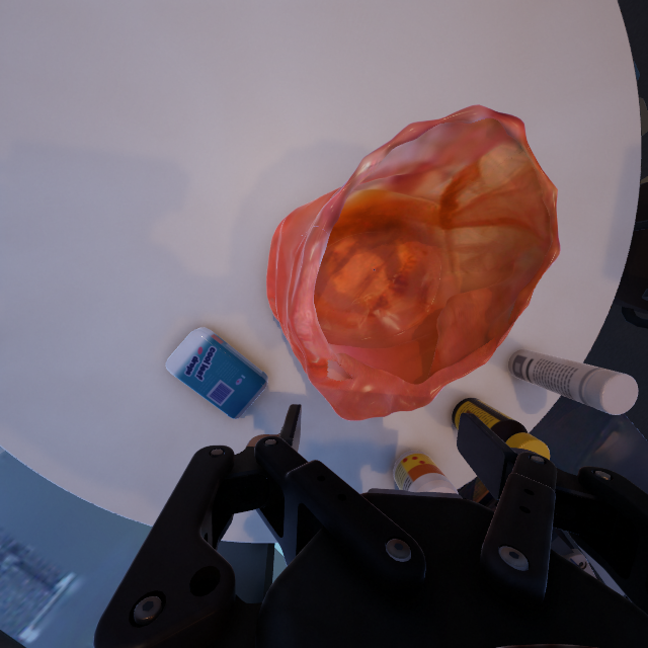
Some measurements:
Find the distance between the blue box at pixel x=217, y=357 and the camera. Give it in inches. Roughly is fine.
12
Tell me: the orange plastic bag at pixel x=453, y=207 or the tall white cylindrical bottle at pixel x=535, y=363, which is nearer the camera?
orange plastic bag
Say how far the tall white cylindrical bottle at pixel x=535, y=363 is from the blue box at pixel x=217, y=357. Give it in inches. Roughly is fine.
15
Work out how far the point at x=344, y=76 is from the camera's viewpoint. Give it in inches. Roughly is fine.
12
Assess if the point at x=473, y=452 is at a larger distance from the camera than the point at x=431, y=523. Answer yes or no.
yes
